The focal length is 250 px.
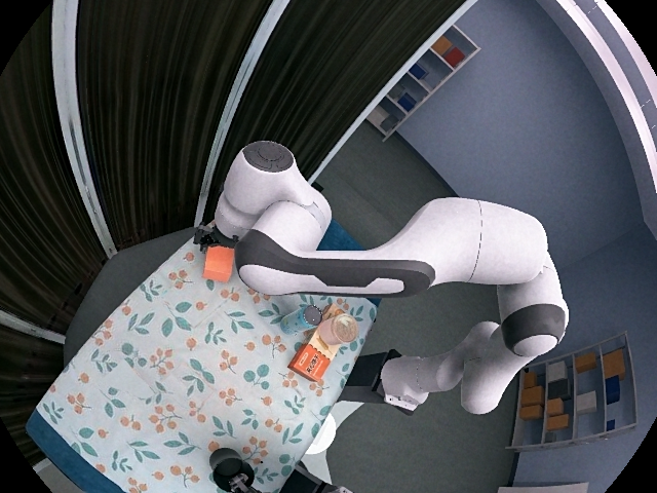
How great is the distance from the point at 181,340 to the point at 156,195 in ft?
2.359

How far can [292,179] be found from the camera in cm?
33.0

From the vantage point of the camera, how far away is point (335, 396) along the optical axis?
2.136ft

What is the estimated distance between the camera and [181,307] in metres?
0.545

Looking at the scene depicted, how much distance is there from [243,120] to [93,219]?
2.415ft

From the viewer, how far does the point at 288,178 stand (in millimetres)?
326

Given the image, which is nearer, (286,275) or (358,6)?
(286,275)

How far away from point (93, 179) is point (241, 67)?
2.071ft

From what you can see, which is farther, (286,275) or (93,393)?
(93,393)

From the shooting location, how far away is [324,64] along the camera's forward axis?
675mm

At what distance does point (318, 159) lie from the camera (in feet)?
3.646

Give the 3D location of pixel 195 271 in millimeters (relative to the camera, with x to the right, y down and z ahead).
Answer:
(-349, 66, 605)

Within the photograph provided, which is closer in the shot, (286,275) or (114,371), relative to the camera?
(286,275)

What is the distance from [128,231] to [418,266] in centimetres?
129.9

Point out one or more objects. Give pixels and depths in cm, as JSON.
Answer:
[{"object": "light blue drink can", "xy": [307, 314], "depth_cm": 57.0}]

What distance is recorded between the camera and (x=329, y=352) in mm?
660

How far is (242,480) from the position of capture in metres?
0.263

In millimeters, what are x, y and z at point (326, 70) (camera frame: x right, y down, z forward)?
(-5, -577, 698)
